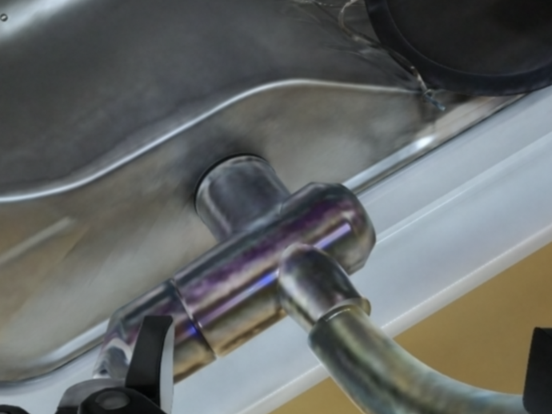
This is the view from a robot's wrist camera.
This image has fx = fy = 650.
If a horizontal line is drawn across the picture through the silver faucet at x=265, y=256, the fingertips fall below it.
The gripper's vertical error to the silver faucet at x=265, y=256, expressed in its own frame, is 2.7 cm down.
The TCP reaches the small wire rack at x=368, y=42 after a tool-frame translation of 6.4 cm to the right, 7.2 cm up and 27.7 cm forward.
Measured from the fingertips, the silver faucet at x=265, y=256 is 14.6 cm away.
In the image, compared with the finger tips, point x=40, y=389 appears lower.
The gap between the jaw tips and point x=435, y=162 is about 29.6 cm.
